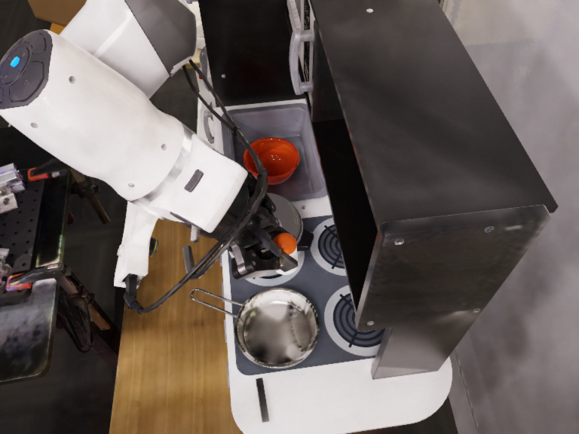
**Question:** How far back from the lens is the silver frying pan at <262, 325> in inches?
**Answer:** 28.3 in

**Question:** What's the distance to the grey strip at <261, 387> from the camera position in inches?
**Answer:** 26.1 in

**Question:** depth of the point at <2, 252> relative to the white shaker at <291, 245>, how much more
(in inches)
**Answer:** 12.1 in

**Question:** Along the viewing direction, how far away is the point at <172, 157> in inches?
**Answer:** 16.2 in

**Question:** Judge whether the point at <136, 64> lies more than 7.4 in away from the camera. Write 1 for yes and 0 for no.
**Answer:** 1

